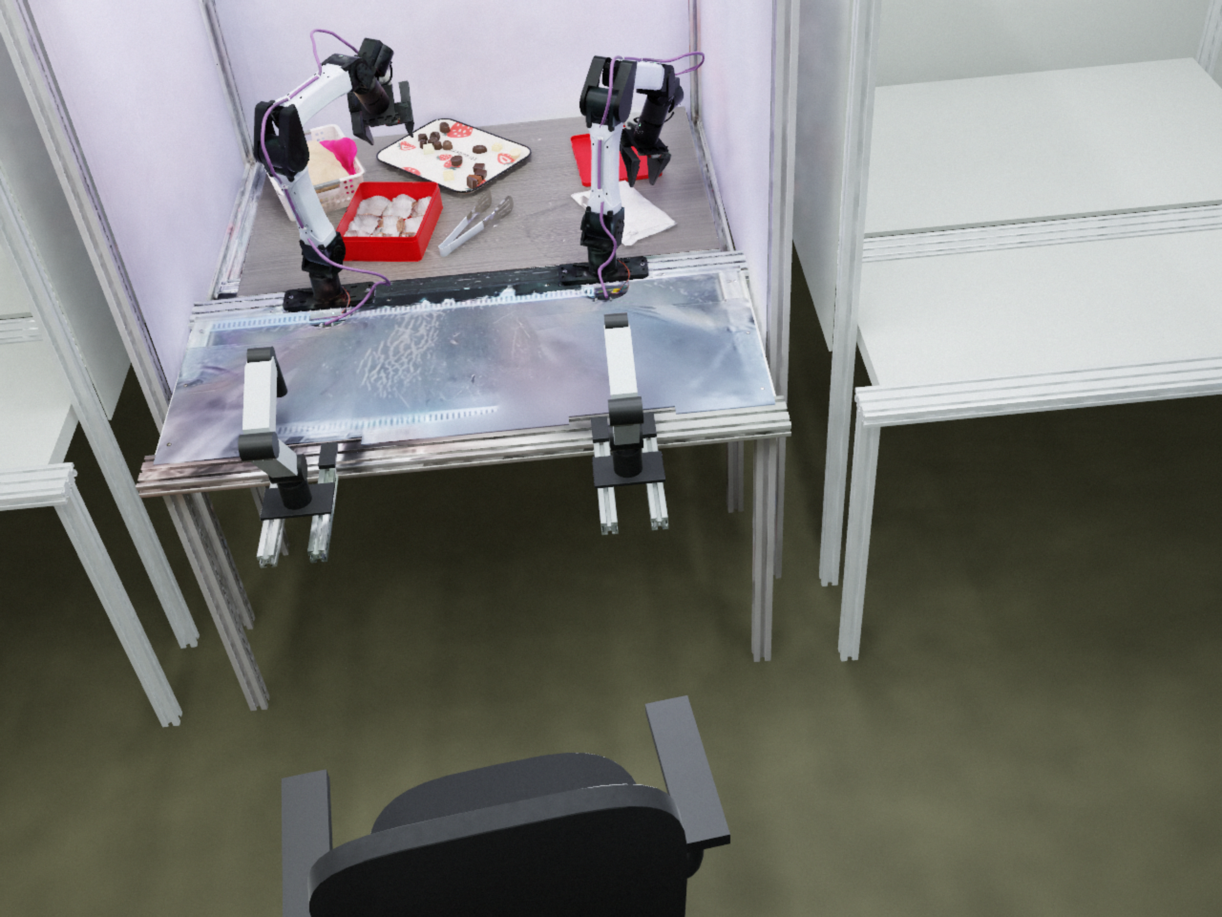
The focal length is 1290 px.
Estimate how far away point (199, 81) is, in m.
3.11
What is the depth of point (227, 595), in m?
2.77
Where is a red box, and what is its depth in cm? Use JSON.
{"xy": [371, 244], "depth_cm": 294.2}
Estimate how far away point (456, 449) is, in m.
2.47
